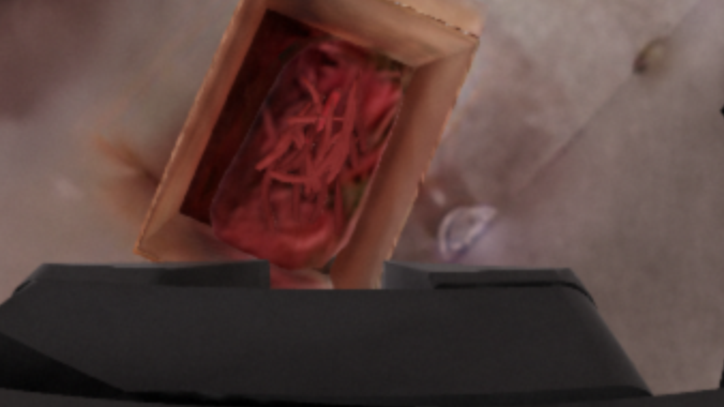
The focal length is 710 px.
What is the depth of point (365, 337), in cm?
7.1
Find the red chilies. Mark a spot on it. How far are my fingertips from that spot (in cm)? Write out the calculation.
Where the fingertips would meet: at (326, 287), depth: about 15.7 cm
Red chilies: at (285, 196), depth: about 65.8 cm
Forward = object depth - fingertip depth = 65.8 - 15.7 = 50.1 cm
Right of the fingertips: about -6.2 cm
Down from the fingertips: about 1.0 cm
Total distance = sqrt(forward^2 + right^2 + down^2) = sqrt(50.1^2 + (-6.2)^2 + 1.0^2) = 50.5 cm
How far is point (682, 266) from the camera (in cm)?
80.3
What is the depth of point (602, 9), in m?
0.779
